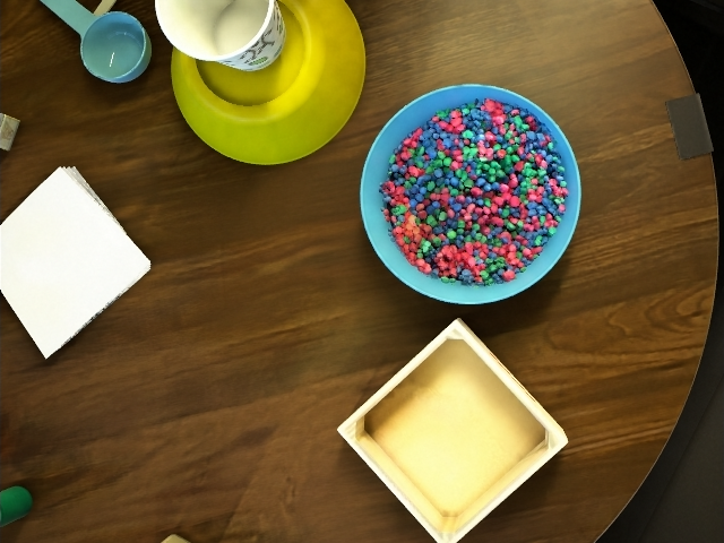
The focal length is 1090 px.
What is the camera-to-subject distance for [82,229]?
3.153ft

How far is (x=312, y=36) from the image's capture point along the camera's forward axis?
0.883m

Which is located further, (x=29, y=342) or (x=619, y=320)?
(x=29, y=342)

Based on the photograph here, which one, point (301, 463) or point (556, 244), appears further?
point (301, 463)

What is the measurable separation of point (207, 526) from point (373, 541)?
148 millimetres

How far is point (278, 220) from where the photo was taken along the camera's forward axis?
3.121ft

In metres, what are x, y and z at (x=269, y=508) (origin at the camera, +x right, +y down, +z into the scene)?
(-0.081, 0.207, 0.950)

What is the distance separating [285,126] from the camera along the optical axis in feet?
2.964

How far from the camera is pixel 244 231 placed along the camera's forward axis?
37.61 inches

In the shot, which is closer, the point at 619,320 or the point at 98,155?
the point at 619,320

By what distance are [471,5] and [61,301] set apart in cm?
44.2

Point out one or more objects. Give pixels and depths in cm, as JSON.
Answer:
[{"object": "light blue measuring scoop", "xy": [126, 40], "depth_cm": 96.8}, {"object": "wooden box", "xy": [451, 439], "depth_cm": 92.2}, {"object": "white napkins", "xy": [45, 272], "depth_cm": 96.3}, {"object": "blue bowl", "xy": [373, 164], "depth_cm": 88.1}]

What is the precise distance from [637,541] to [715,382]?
0.826 feet

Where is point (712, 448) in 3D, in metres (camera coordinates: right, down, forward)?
(0.487, 0.246, 1.511)

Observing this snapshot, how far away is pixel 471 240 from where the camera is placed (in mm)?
889

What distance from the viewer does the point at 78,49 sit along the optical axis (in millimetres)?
978

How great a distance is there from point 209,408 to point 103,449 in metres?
0.105

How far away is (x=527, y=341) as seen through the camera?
921mm
